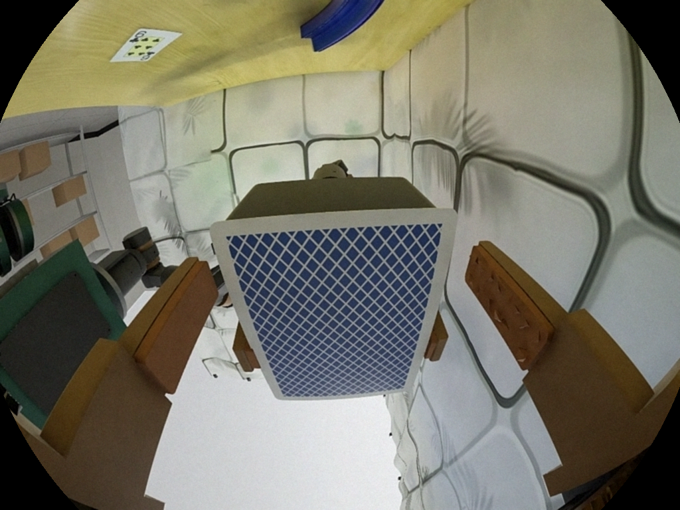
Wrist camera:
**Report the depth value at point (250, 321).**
71 mm

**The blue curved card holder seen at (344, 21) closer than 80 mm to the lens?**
nope

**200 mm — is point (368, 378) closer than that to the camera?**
yep

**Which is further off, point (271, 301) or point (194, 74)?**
point (194, 74)

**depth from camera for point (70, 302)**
254 mm

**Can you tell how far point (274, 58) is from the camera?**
348 mm

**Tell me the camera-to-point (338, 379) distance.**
90 mm

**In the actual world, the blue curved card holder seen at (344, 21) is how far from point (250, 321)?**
297 mm

